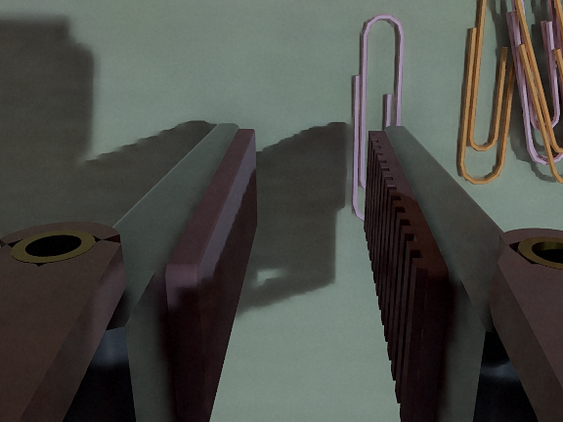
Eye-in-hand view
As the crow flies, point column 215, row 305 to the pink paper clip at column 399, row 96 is 7.7cm.
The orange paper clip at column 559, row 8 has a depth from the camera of 11.3cm.
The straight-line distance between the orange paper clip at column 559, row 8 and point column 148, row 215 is 9.4cm.
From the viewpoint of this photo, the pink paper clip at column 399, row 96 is 12.6cm away.
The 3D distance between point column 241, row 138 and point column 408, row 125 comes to 4.6cm.
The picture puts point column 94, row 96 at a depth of 13.1cm.
